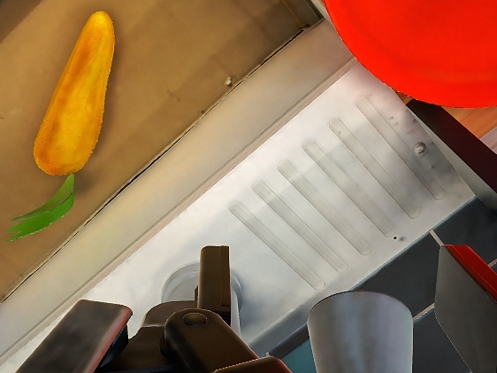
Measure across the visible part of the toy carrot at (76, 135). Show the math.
Physical span ~ 3.6 cm
Opposite edges: (42, 122), (96, 143)
Span in pixels = sqrt((96 - 42)**2 + (143 - 122)**2) = 58 px
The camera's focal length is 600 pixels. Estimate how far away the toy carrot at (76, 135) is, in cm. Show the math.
Depth = focal length * physical span / span in pixels = 600 * 3.6 / 58 = 37.2 cm
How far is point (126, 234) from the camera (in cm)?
38.1
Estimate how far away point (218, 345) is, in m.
0.11
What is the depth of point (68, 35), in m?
0.38
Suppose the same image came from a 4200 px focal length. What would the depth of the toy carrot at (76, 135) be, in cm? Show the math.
Depth = focal length * physical span / span in pixels = 4200 * 3.6 / 58 = 260.7 cm
